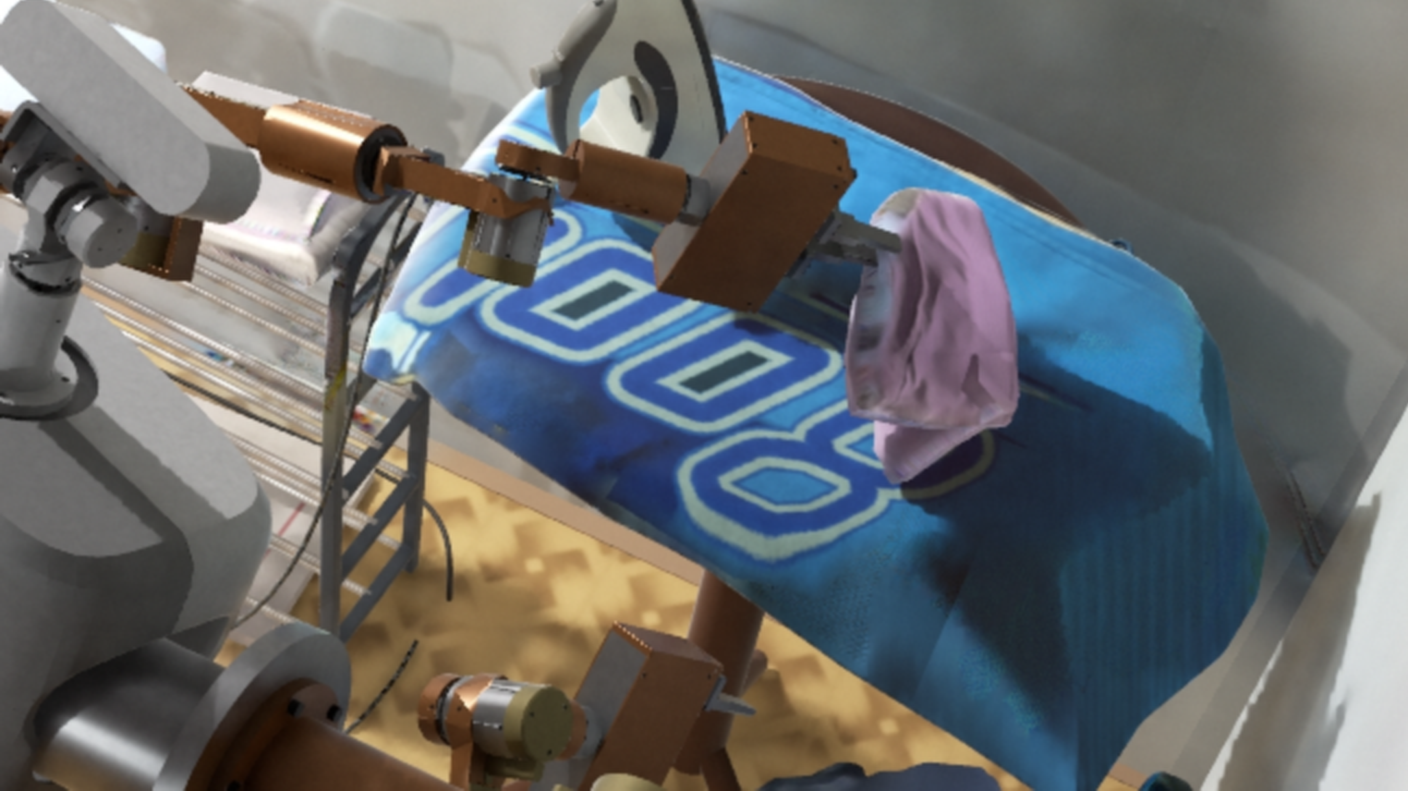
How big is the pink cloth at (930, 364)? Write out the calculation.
Physical size ≈ 21.3 cm
Edge pixels: (924, 190), (934, 461)
Size in the image = sqrt((934 - 924)^2 + (461 - 190)^2) = 271 px
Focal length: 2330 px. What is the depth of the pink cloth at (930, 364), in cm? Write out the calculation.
Distance from the camera = focal length * physical size / size in the image = 2330 * 21.3 / 271 = 183.1 cm
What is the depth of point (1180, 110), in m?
2.10
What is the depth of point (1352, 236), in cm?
211.1
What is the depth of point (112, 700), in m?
1.18
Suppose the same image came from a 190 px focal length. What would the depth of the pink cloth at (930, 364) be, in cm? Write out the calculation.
Distance from the camera = focal length * physical size / size in the image = 190 * 21.3 / 271 = 14.9 cm
